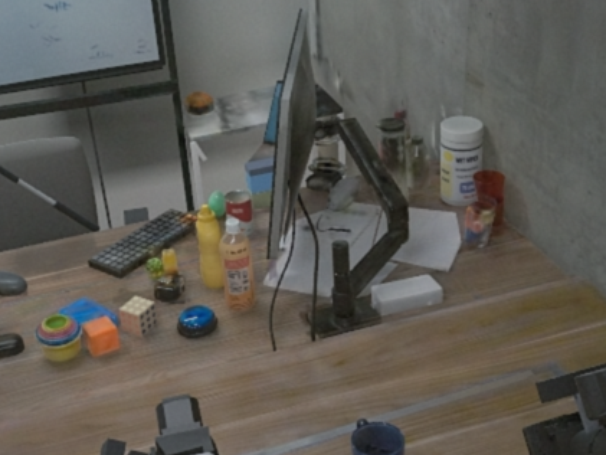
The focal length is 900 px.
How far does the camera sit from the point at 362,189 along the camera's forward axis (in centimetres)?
246.2

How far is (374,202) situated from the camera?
7.852ft

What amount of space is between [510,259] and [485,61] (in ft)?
1.652

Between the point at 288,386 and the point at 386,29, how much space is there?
1455 mm

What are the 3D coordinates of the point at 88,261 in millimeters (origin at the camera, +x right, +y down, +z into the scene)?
(-515, 81, 2186)

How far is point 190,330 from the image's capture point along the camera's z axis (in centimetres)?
190.8

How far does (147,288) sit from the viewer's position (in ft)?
6.881

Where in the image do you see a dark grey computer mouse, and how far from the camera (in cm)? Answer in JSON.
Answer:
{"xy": [10, 285], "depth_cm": 209.2}

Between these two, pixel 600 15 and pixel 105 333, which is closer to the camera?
pixel 600 15

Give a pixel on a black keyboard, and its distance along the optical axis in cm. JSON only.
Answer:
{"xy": [164, 229], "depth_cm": 228.2}

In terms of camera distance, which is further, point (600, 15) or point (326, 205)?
point (326, 205)

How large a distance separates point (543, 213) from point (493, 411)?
650 mm

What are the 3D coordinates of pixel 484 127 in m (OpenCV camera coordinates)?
(0.465, -0.257, 2.306)

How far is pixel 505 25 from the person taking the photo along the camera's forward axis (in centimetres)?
209.8

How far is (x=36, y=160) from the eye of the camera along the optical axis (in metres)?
2.664

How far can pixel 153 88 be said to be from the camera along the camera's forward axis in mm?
3056

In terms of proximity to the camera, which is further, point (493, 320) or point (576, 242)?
point (576, 242)

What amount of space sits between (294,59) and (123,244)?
0.623m

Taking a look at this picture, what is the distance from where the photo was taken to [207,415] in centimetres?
164.9
